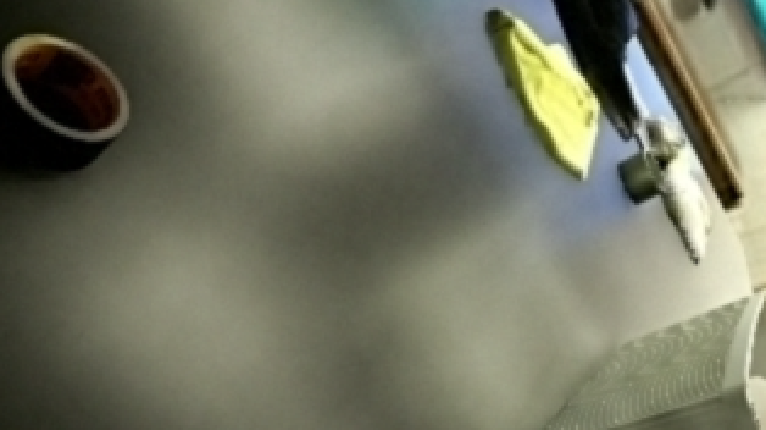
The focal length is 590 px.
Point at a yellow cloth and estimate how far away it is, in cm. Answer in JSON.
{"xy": [535, 84], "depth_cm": 76.5}
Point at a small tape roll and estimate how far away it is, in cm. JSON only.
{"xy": [108, 108], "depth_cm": 25.3}
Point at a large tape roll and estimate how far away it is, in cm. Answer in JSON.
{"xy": [642, 179], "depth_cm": 101.9}
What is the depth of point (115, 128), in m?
0.24
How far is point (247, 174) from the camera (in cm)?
32.9
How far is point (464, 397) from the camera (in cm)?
41.7
